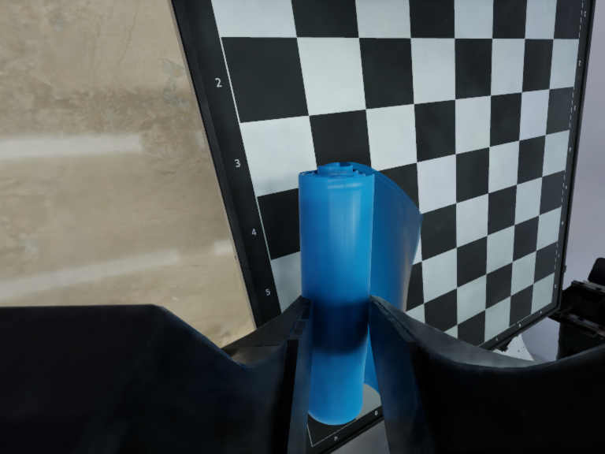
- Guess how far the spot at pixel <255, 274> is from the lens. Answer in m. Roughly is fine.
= 0.15
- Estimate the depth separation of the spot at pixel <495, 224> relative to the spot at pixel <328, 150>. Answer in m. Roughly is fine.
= 0.06
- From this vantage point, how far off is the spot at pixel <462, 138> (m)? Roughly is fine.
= 0.18
